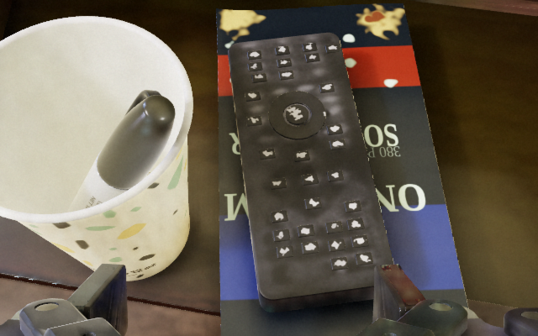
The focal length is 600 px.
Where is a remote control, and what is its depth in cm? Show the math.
Pixel: (275, 92)
Edges: (243, 179), (369, 163)
Apparent span = sqrt((369 - 243)**2 + (179 - 163)**2) = 127 px
Real span ~ 5.7 cm
Depth = focal length * real span / apparent span = 600 * 5.7 / 127 = 26.9 cm
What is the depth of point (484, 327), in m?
0.138
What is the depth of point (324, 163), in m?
0.268
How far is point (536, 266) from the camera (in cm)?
30.1
